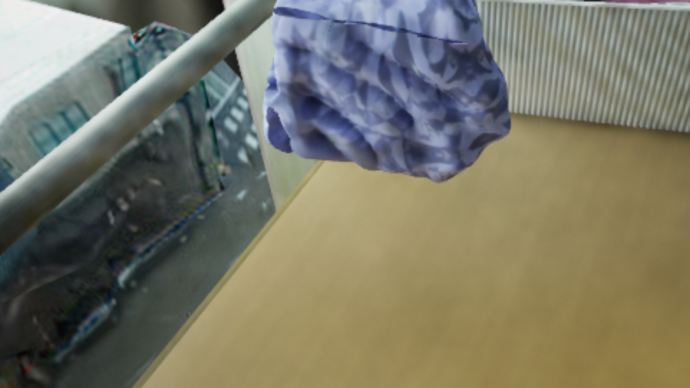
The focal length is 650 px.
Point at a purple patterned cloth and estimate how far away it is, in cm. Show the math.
Location: (356, 55)
Edge pixels: (274, 46), (500, 70)
Size in the image = √((500 - 274)² + (70 - 46)²) = 227 px
Actual size ≈ 16.0 cm
Depth = focal length · actual size / size in the image = 650 · 16.0 / 227 = 45.8 cm
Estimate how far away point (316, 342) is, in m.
0.573
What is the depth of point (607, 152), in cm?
69.5
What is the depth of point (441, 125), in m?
0.452
